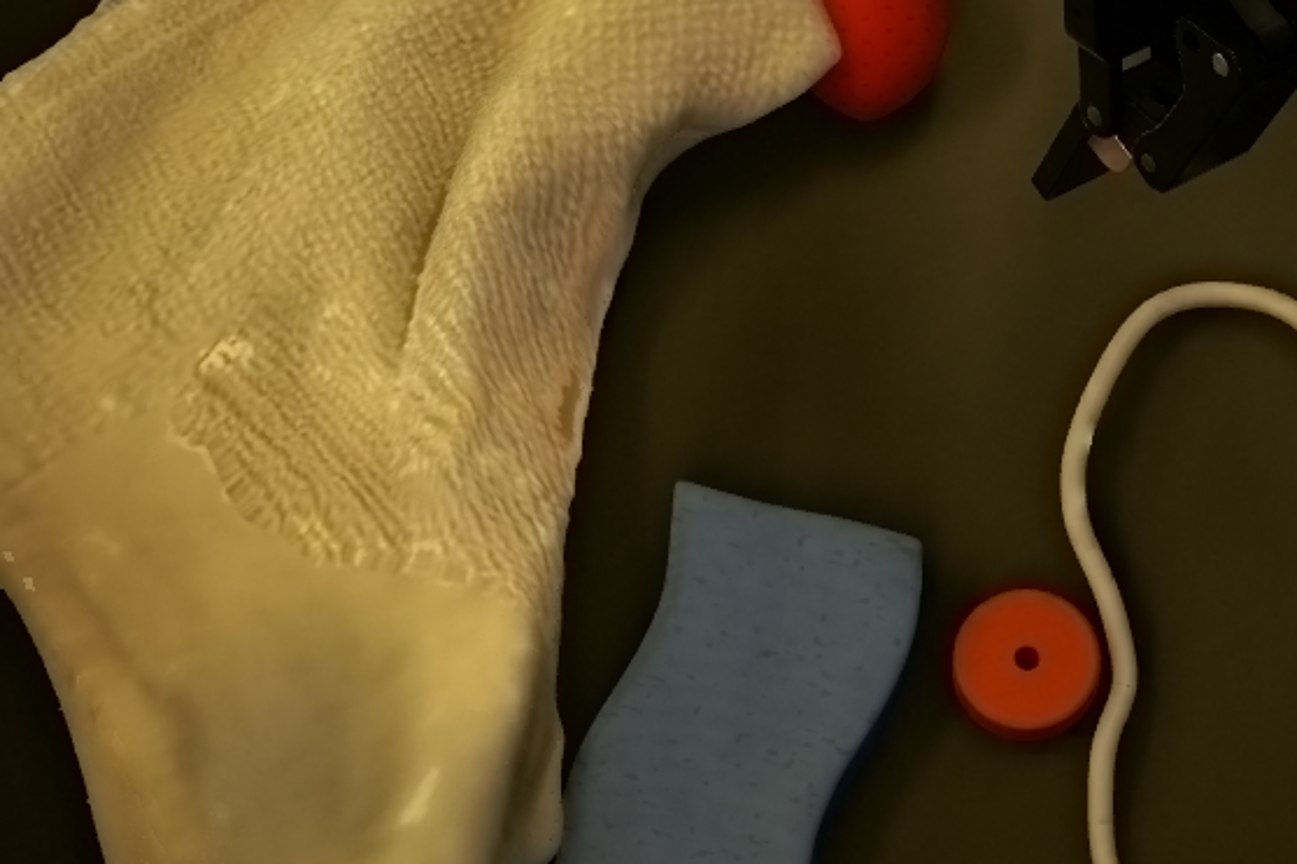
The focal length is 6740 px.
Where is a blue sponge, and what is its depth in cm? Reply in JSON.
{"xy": [795, 662], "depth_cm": 166.2}
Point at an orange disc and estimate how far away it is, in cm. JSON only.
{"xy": [995, 643], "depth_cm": 167.5}
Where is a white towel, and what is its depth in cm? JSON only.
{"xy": [343, 578], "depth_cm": 164.9}
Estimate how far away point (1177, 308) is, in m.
1.713
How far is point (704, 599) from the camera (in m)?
1.667
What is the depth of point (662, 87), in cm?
169.1
